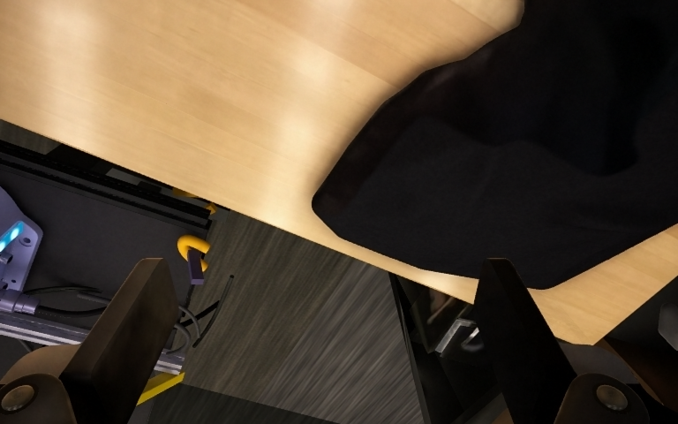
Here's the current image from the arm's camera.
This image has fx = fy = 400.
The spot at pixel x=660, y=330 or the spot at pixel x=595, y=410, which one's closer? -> spot at pixel x=595, y=410
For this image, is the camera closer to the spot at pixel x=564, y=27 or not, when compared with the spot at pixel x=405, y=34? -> yes
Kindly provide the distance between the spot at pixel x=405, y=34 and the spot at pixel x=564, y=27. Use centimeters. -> 11.7
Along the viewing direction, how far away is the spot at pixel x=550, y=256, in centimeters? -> 41.8
